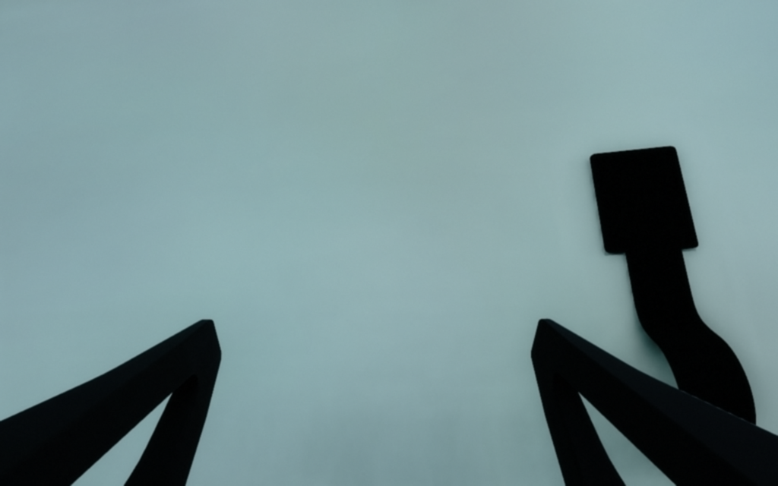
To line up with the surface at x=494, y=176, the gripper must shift right.
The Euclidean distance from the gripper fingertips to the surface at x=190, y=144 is 0.183 m.
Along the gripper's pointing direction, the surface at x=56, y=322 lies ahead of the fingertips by 0.085 m.
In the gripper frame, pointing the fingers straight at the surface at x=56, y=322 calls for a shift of 0.173 m to the left and 0.065 m down.
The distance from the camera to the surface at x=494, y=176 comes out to 0.190 m.
